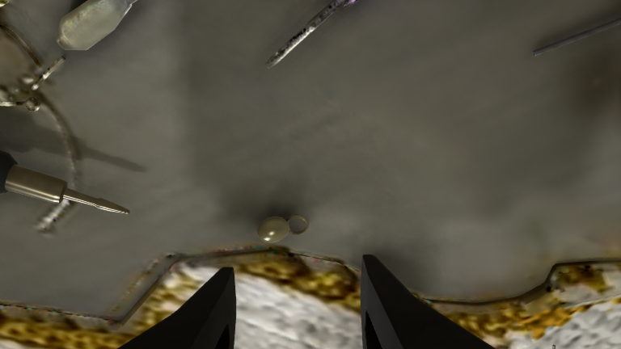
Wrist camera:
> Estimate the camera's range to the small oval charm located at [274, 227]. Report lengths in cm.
About 18.8 cm.
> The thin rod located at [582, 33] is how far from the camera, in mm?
About 163 mm.
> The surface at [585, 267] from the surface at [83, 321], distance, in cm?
About 15.3 cm.
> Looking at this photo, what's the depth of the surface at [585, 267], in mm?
About 196 mm.
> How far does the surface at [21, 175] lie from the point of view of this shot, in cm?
About 16.9 cm.
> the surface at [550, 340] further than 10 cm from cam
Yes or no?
Yes.
